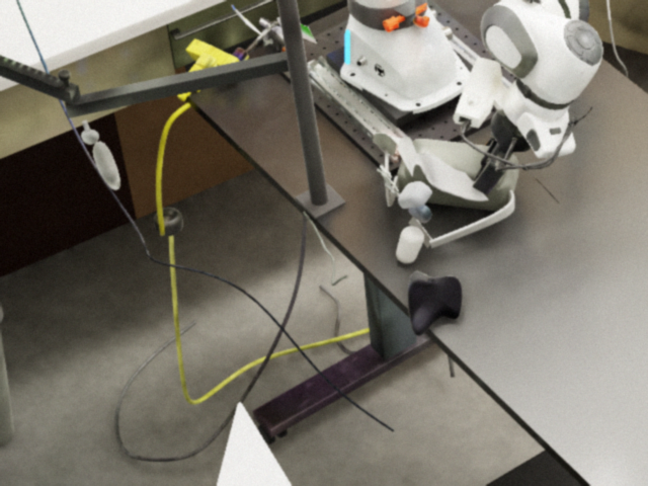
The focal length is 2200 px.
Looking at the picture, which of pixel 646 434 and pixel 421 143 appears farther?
pixel 421 143

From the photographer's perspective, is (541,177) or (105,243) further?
(105,243)

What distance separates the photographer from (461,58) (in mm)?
3572

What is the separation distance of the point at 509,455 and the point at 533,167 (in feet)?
3.469

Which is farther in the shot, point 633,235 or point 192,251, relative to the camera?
point 192,251

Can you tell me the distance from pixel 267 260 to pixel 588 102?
113.5cm

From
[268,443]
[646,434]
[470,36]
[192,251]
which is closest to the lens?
[646,434]

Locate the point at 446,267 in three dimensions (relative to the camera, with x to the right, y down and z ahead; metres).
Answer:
(0.183, 0.037, 3.315)

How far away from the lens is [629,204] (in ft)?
11.074

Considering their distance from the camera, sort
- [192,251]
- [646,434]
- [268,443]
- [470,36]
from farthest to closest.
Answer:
[192,251]
[268,443]
[470,36]
[646,434]

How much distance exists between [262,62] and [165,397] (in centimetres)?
120.2

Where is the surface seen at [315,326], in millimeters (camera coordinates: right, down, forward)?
(-17, 165, 4367)

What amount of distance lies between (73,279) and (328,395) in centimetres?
67.4

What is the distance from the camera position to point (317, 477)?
4.097m

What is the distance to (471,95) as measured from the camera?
3228 millimetres

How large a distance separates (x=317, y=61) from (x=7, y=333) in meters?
1.117

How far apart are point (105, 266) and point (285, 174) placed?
1127 millimetres

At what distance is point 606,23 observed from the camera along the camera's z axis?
429.7 centimetres

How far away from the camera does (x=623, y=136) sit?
137.13 inches

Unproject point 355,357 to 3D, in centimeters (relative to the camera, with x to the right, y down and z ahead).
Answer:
(6.1, 21.9, 420.8)

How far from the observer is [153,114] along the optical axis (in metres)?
4.470

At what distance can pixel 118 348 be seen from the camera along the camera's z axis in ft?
14.343

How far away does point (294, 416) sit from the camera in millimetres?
4119
